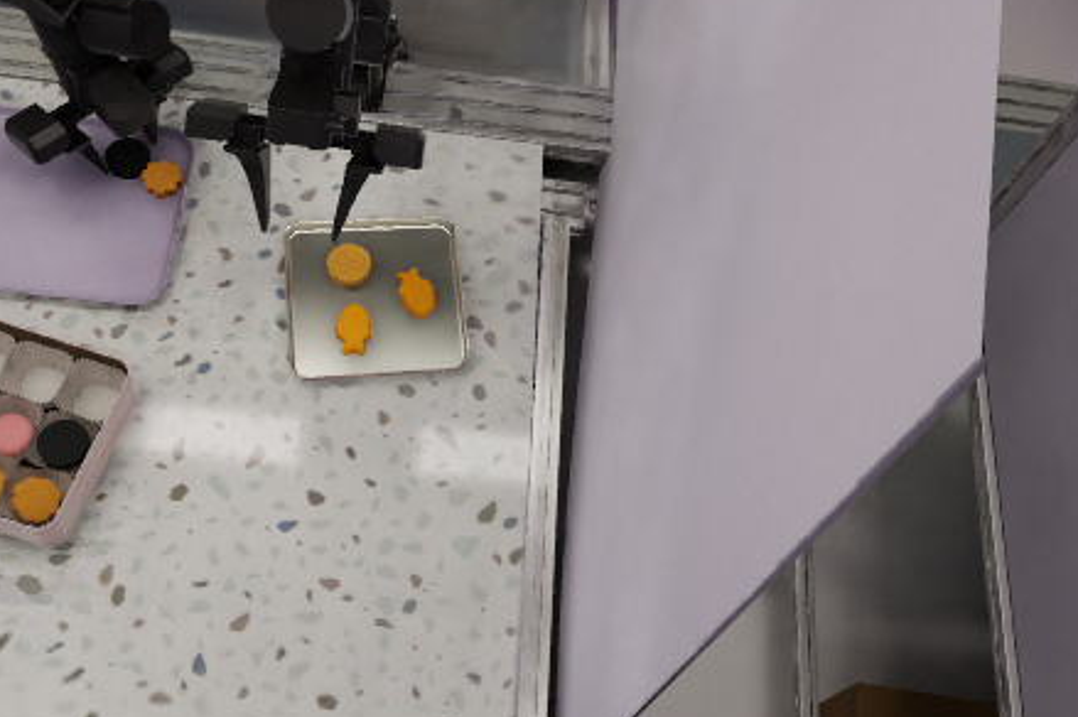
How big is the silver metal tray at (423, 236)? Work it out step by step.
Physical span ≈ 18.2 cm
Edge pixels: (287, 302), (461, 292)
Span in pixels = √((461 - 287)² + (302 - 292)²) = 174 px
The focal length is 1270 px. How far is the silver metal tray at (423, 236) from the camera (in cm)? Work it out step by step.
Depth = focal length × physical span / span in pixels = 1270 × 18.2 / 174 = 132.8 cm
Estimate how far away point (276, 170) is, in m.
1.402
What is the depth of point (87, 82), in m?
1.233
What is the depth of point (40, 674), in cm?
113.9
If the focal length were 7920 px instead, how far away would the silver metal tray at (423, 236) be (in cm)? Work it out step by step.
Depth = focal length × physical span / span in pixels = 7920 × 18.2 / 174 = 828.4 cm
